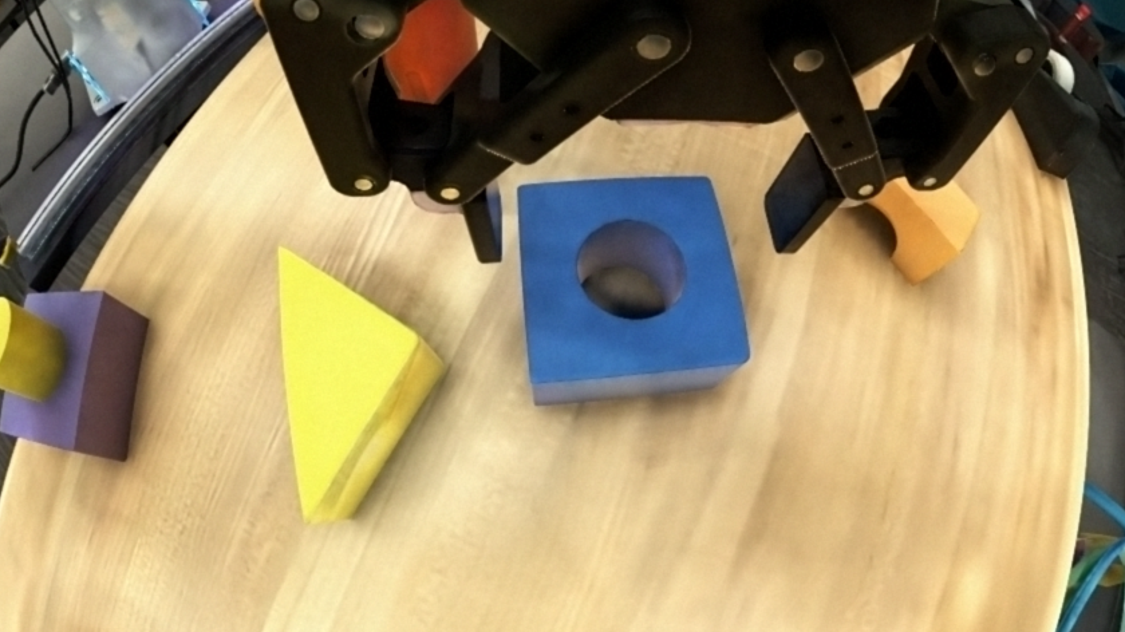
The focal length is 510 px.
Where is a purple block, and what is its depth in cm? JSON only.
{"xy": [97, 340], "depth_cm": 16.7}
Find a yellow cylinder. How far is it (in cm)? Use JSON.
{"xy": [32, 342], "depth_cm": 13.9}
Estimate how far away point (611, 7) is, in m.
0.07
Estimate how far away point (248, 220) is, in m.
0.23
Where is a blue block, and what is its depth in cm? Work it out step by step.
Location: (647, 230)
Edges: (624, 178), (642, 396)
Apparent span = sqrt((642 - 624)^2 + (396 - 178)^2) = 219 px
Physical span ≈ 8.1 cm
Depth = focal length * physical span / apparent span = 510 * 8.1 / 219 = 18.9 cm
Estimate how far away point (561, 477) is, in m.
0.19
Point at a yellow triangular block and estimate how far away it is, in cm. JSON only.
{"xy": [372, 392], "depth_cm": 15.7}
